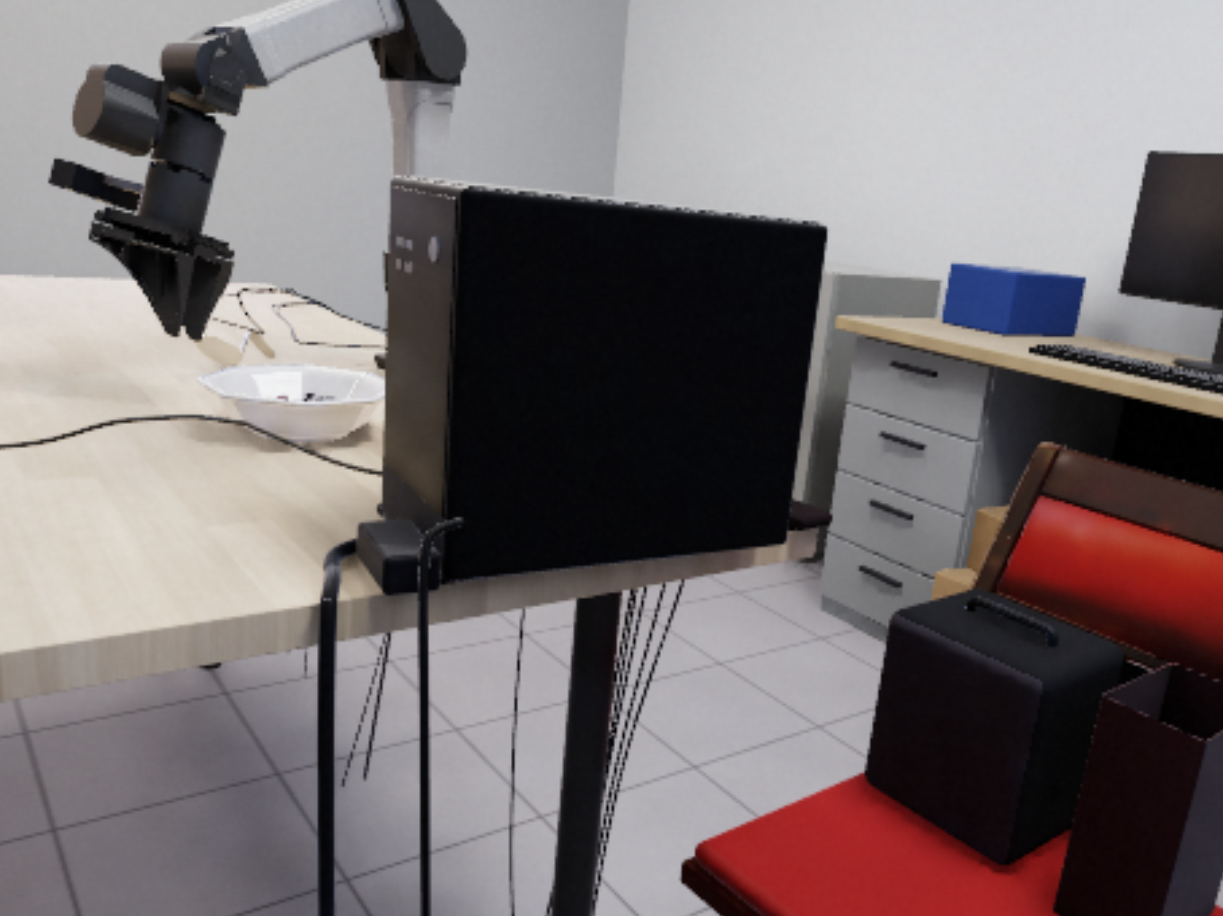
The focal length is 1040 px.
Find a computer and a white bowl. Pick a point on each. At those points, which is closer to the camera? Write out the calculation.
Computer: at (647, 435), depth ≈ 71.6 cm
White bowl: at (270, 416), depth ≈ 92.6 cm
Compare the depths: 71.6 < 92.6
Closer: computer
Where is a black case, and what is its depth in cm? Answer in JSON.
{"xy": [998, 699], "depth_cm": 90.8}
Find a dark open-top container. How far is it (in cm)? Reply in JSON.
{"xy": [1173, 847], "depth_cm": 79.5}
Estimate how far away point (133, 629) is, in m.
0.565
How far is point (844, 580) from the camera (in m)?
2.621
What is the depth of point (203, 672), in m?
2.044
